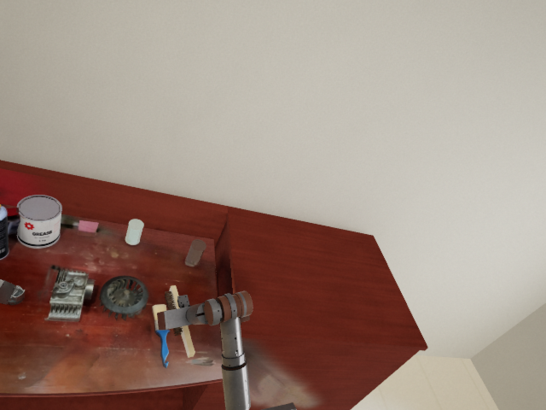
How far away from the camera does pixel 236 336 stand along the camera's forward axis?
0.837 metres

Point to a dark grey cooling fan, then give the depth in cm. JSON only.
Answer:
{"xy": [117, 295], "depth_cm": 112.5}

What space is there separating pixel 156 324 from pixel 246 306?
0.419 metres

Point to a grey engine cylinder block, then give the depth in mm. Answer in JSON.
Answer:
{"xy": [66, 304], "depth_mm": 1003}

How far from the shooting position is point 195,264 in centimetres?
134.7

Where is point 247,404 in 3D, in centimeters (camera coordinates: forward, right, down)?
(84.4, -5.6, 44.6)

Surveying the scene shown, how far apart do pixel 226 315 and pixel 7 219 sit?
700mm

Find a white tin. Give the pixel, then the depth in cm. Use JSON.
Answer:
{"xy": [32, 235], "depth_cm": 113.1}

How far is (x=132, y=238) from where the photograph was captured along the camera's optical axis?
1301mm

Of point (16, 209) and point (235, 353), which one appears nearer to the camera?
point (235, 353)

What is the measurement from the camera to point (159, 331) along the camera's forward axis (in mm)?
1109

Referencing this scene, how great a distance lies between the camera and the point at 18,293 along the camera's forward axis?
103.0 cm

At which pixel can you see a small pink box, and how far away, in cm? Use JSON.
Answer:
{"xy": [90, 229], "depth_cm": 127.6}

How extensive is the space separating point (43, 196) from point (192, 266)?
523 mm

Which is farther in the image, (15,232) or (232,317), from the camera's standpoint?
(15,232)

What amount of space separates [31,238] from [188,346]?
0.589 m

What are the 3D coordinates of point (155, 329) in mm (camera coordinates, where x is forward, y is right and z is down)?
(1110, -345, 365)

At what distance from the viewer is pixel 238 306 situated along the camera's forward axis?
2.745 ft

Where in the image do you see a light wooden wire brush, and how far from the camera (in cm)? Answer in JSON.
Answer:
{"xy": [184, 334], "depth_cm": 103.4}

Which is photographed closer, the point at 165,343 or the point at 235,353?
the point at 235,353

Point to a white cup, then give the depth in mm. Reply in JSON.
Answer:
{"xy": [134, 234], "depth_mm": 1289}

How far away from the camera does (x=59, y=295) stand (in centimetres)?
97.5

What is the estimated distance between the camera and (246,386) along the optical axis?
845 millimetres
